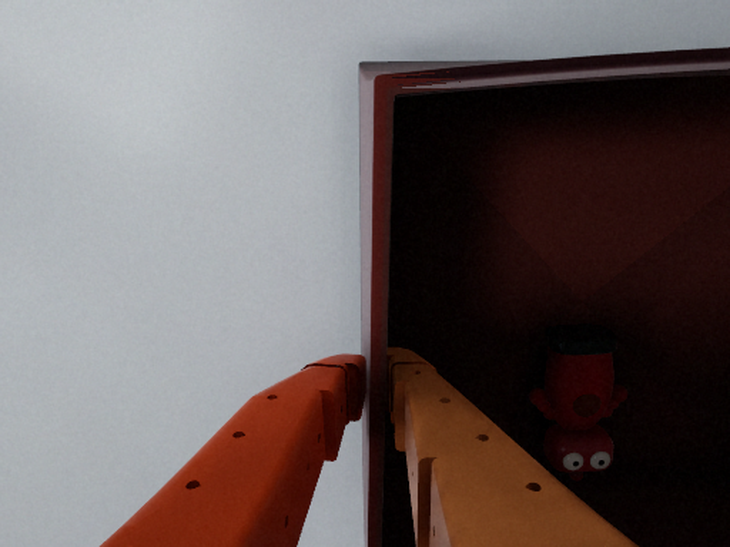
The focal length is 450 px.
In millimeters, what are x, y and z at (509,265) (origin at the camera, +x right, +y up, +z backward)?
(38, 2, -120)

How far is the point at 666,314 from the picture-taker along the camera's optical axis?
0.125 metres

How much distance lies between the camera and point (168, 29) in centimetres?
11.1

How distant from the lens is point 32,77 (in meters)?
0.115

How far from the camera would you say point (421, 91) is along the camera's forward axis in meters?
0.060

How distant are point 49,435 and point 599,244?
18.2 cm

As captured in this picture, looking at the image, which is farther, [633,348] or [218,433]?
[633,348]

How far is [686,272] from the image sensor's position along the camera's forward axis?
4.75 inches

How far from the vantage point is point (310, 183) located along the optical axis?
0.124 m

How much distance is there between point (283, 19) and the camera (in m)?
0.110

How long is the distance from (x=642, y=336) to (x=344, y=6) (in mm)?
118

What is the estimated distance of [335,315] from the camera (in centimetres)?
13.7

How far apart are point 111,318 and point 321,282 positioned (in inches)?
2.56

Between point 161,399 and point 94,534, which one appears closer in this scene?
point 161,399

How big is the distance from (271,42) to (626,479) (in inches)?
6.30

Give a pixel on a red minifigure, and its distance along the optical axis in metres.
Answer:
(571, 388), 0.117 metres

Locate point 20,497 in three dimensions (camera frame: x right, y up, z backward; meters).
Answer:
(-0.123, -0.080, -0.163)

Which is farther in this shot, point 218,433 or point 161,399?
point 161,399
